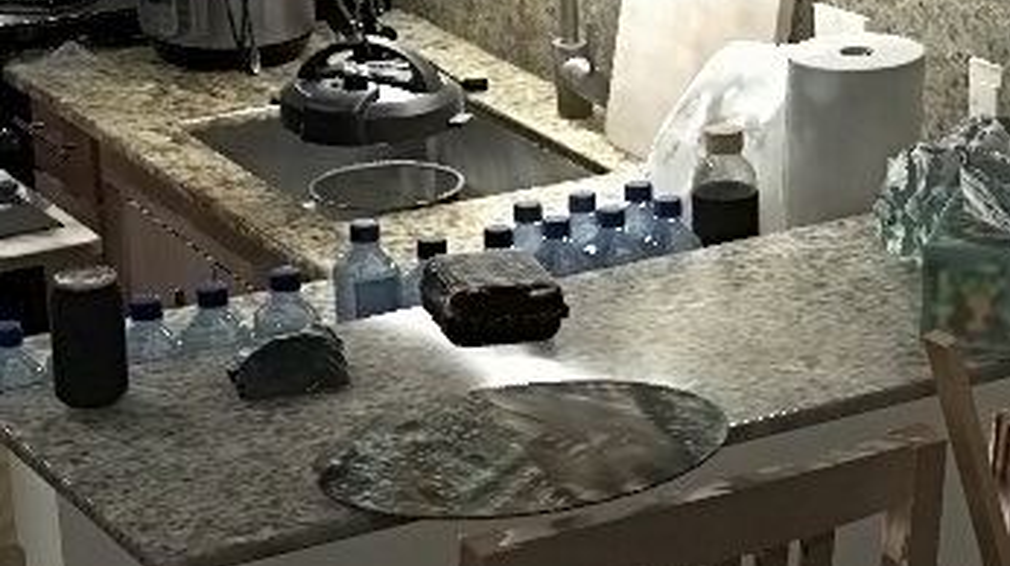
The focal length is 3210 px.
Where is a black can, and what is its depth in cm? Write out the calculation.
Position in the image: (77, 316)
Edges: (84, 265), (92, 408)
Apparent span = sqrt((92 - 84)^2 + (408 - 265)^2) = 143 px
Actual span: about 13.2 cm
Distance from the camera = focal length * actual span / apparent span = 3210 * 13.2 / 143 = 296.3 cm
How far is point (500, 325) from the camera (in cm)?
309.9
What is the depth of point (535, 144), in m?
4.278
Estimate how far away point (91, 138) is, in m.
4.386
